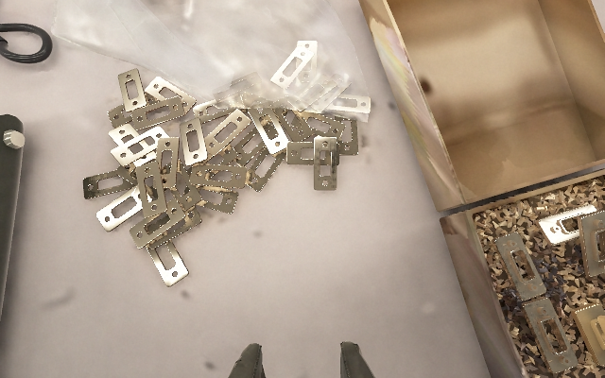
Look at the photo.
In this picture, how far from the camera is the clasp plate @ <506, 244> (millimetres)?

178

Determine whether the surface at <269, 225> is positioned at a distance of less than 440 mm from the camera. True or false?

true

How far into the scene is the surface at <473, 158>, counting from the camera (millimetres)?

200

